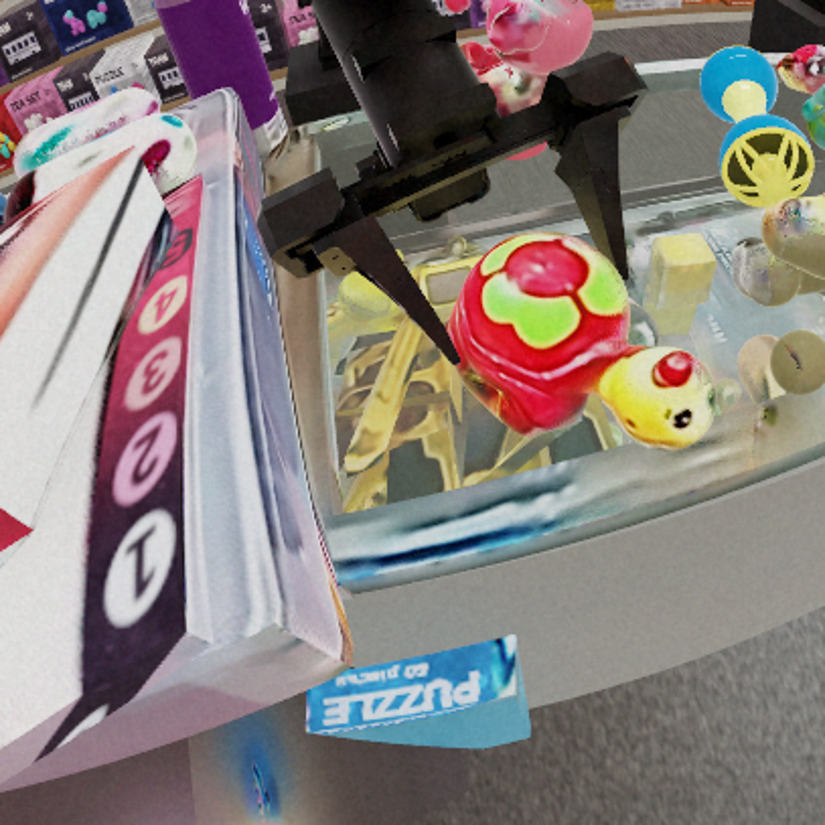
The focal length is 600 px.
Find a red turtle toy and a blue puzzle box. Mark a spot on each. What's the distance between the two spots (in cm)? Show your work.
Red turtle toy: pixel (548, 315), depth ≈ 23.2 cm
Blue puzzle box: pixel (463, 698), depth ≈ 23.0 cm
Offset across the image ≈ 17.0 cm
Depth offset = 23.2 − 23.0 = 0.2 cm
Distance = √(offset across the image² + depth offset²) = √(17.0² + 0.2²) = 17.0 cm
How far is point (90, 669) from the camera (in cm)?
11.9
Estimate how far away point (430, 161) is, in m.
0.259
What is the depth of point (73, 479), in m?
0.158
